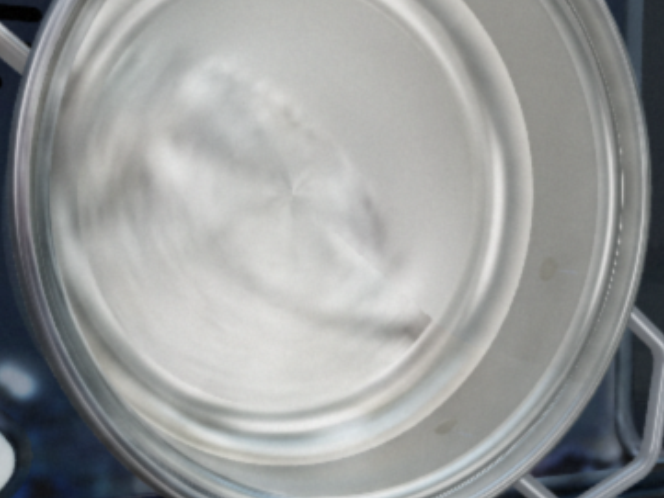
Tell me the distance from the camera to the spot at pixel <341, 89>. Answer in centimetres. 17.4cm.
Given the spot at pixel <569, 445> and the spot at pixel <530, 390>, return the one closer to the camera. The spot at pixel <530, 390>.
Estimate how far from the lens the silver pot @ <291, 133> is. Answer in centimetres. 17.1cm.
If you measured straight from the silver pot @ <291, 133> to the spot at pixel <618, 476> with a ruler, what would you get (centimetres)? 8.0cm.
